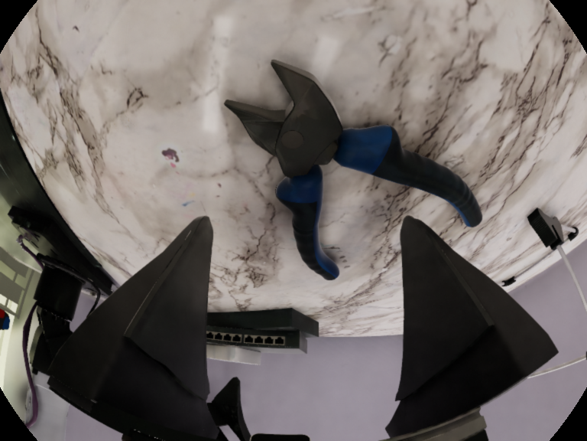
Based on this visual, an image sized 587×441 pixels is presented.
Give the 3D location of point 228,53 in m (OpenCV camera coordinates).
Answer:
(-0.022, -0.058, 0.064)

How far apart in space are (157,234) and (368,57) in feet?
0.57

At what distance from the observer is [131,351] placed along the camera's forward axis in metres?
0.04

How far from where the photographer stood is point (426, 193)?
116 mm

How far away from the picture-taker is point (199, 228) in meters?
0.08

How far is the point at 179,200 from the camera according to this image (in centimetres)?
12.6

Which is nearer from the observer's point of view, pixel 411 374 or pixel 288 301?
pixel 411 374

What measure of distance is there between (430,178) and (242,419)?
423 millimetres

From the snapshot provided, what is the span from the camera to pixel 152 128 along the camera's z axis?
0.09 metres

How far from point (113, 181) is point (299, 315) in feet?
0.89

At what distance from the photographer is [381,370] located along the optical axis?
1.727ft

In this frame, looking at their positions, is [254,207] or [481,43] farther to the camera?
[254,207]

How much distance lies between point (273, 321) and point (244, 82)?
280 mm

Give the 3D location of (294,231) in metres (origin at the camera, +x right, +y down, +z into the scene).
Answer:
(0.001, 0.006, 0.126)

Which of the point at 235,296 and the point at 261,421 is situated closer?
the point at 235,296

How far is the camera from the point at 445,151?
9.2 cm

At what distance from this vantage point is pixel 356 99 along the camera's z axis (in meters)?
0.08
